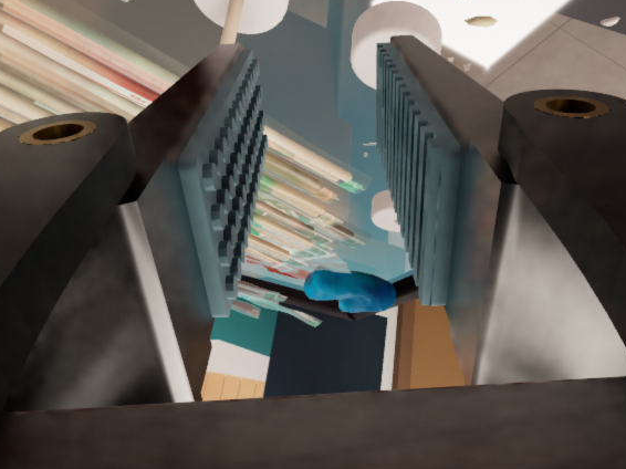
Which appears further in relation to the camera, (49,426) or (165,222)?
(165,222)

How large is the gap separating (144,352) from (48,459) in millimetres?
28

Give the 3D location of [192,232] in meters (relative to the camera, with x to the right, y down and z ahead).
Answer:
(-0.014, 0.000, 0.059)

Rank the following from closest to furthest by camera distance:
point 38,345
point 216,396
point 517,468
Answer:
point 517,468, point 38,345, point 216,396

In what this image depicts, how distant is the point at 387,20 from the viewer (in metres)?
0.159

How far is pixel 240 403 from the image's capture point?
0.92 inches

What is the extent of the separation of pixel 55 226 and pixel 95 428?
13mm

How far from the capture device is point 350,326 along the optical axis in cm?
49.2

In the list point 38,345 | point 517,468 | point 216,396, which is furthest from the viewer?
point 216,396

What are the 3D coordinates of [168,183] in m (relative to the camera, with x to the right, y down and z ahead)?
(-0.014, -0.005, 0.052)

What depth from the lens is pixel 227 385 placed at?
0.427 m

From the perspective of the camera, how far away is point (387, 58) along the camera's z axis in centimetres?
9.2

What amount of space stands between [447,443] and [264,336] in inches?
17.40

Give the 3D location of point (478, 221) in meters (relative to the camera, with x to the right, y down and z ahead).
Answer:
(0.016, -0.001, 0.049)

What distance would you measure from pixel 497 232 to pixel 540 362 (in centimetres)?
1.7

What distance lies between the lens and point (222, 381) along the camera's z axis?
0.426 m

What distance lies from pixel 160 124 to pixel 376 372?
459 mm

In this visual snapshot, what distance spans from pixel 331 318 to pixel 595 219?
18.36 inches

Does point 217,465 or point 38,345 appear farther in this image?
point 38,345

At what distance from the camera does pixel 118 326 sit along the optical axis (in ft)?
0.159

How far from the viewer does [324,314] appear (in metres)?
0.484

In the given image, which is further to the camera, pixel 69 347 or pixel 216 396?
pixel 216 396

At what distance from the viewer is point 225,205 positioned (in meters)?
0.064
